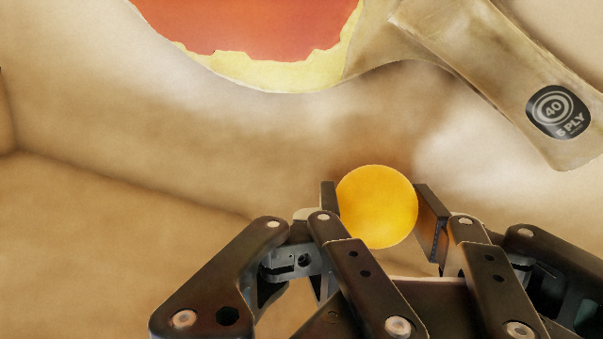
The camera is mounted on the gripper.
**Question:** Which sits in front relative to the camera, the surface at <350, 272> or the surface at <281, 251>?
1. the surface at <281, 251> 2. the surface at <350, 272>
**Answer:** 2

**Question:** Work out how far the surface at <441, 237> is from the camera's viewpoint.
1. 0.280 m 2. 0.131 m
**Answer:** 2

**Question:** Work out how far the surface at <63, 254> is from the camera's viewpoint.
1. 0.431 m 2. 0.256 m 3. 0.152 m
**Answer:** 3

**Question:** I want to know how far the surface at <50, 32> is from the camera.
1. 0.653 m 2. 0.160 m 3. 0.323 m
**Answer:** 2

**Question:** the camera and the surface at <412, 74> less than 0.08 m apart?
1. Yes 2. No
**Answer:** 2

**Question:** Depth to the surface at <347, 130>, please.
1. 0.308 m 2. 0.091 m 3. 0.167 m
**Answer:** 3

